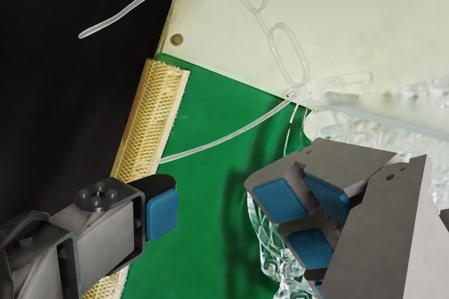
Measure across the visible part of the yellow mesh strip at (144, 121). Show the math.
Physical size ≈ 4.1 cm
Endpoints: (128, 116), (174, 131)
Size in pixels = √((174 - 128)² + (131 - 116)²) = 48 px
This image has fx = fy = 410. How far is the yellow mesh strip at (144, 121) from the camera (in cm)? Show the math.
Distance from the camera = focal length · physical size / size in pixels = 410 · 4.1 / 48 = 35.0 cm
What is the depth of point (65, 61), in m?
0.69
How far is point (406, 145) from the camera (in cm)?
33.8
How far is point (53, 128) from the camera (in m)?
0.69
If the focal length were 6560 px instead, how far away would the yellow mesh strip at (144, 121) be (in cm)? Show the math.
Distance from the camera = focal length · physical size / size in pixels = 6560 · 4.1 / 48 = 560.3 cm
